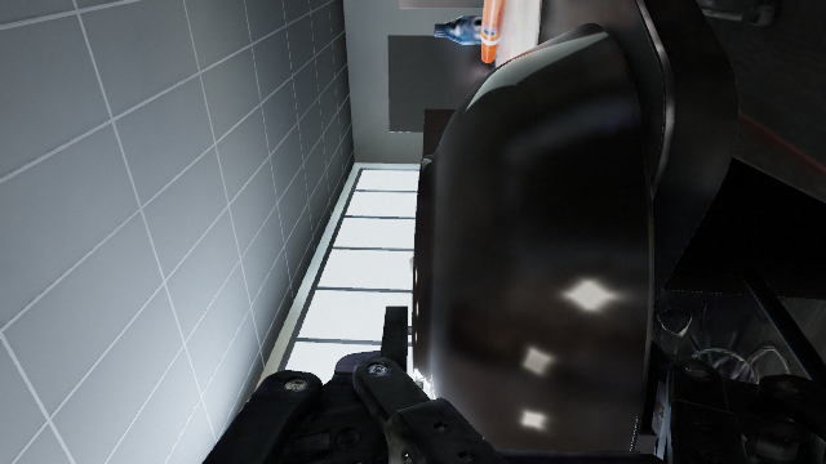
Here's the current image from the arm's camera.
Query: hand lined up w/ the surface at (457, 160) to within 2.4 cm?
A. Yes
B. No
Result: B
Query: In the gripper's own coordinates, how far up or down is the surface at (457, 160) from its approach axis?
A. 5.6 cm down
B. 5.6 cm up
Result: B
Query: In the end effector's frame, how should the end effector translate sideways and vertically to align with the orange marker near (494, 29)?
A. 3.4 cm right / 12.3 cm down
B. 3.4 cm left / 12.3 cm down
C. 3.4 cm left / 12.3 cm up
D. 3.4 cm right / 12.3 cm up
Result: D
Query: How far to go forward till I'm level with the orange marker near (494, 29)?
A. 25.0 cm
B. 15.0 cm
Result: A
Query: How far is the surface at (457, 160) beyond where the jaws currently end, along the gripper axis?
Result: 1.0 cm.
